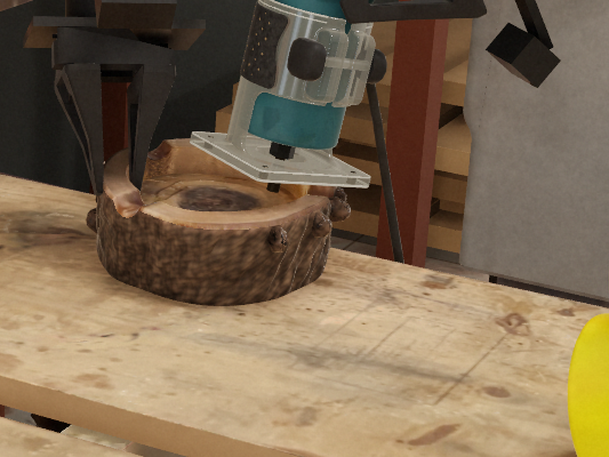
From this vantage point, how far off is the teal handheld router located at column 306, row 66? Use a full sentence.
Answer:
The camera sees the teal handheld router located at column 306, row 66 at a depth of 44.5 inches.
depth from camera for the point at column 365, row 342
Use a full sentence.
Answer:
The depth at the point at column 365, row 342 is 44.2 inches.
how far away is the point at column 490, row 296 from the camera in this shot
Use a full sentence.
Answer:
From the lens, the point at column 490, row 296 is about 47.4 inches away.
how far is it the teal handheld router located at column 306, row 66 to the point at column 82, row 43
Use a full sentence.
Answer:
Going straight from the teal handheld router located at column 306, row 66 to the point at column 82, row 43 covers 5.4 inches.
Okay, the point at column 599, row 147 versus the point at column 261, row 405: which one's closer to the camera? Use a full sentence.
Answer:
Of the point at column 599, row 147 and the point at column 261, row 405, the camera is closer to the point at column 261, row 405.
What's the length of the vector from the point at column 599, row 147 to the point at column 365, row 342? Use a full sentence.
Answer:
The distance from the point at column 599, row 147 to the point at column 365, row 342 is 19.4 inches.
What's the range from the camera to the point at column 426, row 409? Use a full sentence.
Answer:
The z-distance from the camera to the point at column 426, row 409 is 41.1 inches.
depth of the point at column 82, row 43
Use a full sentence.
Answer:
The distance between the lens and the point at column 82, row 43 is 46.0 inches.
